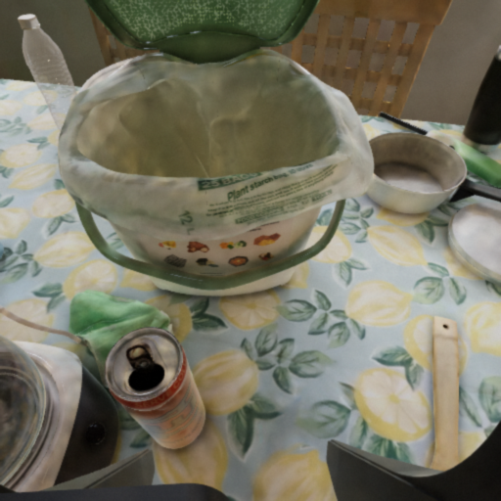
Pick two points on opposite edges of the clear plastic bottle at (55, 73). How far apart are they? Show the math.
Actual span ~ 6.2 cm
Edge pixels: (36, 83), (67, 68)
Span in pixels = sqrt((67 - 36)**2 + (83 - 68)**2) = 34 px
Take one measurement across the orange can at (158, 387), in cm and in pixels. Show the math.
Actual span ~ 5.7 cm
Edge pixels: (119, 402), (192, 376)
Span in pixels = sqrt((192 - 119)**2 + (402 - 376)**2) = 77 px
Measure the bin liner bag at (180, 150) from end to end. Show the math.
Actual span ~ 29.3 cm
Edge pixels: (57, 157), (367, 140)
Span in pixels = sqrt((367 - 57)**2 + (157 - 140)**2) = 310 px
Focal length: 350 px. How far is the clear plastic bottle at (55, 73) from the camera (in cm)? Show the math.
Depth = focal length * actual span / span in pixels = 350 * 6.2 / 34 = 63.8 cm
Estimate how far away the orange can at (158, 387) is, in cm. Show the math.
Depth = focal length * actual span / span in pixels = 350 * 5.7 / 77 = 25.9 cm
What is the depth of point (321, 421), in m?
0.365
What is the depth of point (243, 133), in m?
0.443
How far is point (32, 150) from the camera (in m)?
0.684
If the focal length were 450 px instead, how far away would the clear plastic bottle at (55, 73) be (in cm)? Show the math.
Depth = focal length * actual span / span in pixels = 450 * 6.2 / 34 = 82.1 cm
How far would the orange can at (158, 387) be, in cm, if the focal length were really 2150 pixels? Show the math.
Depth = focal length * actual span / span in pixels = 2150 * 5.7 / 77 = 159.2 cm
